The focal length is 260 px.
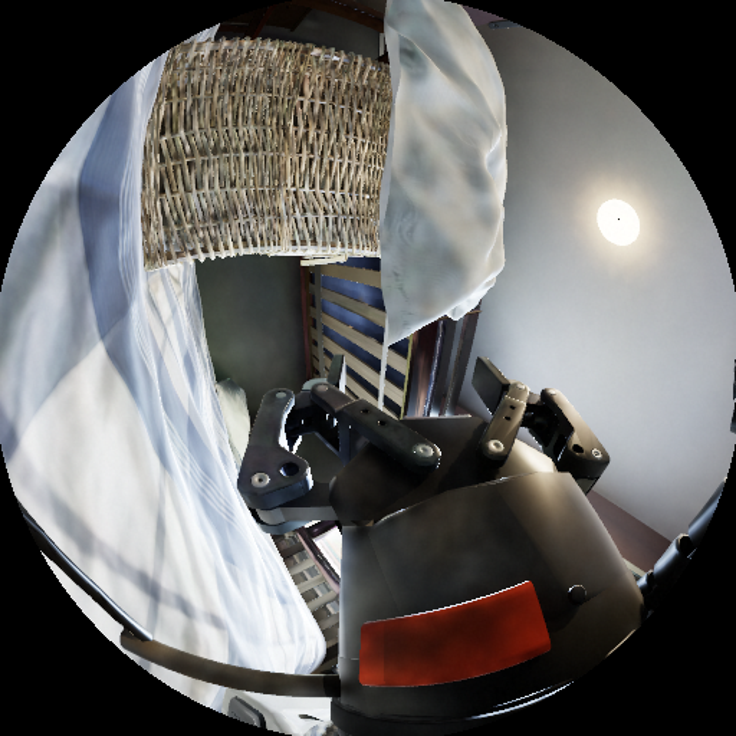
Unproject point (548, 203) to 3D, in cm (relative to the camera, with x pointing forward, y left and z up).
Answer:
(111.4, -113.5, 103.6)

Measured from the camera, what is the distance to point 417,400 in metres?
1.034

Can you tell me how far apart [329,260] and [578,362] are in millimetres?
1657

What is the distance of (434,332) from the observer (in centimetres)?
91.5

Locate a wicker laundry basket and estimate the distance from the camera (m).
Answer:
(214, 189), 0.204 m

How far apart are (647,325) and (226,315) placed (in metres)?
2.567

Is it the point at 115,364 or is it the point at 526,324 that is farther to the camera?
the point at 526,324

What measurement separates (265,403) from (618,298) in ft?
5.786

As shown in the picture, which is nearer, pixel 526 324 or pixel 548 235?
pixel 548 235

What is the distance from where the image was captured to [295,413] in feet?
0.363

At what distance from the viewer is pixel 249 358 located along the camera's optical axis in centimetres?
167.9

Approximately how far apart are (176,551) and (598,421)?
1984 millimetres

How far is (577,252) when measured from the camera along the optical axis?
1.088 meters

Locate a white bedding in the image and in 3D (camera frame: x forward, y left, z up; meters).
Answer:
(430, 240), at (0.129, -0.035, 0.071)

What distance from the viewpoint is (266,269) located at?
4.941 ft

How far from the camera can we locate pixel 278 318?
1698 millimetres

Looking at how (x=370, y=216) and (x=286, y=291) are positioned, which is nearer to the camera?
(x=370, y=216)

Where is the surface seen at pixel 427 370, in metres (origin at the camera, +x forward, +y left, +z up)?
(0.983, -0.231, -0.008)

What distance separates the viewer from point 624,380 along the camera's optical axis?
101.5 cm
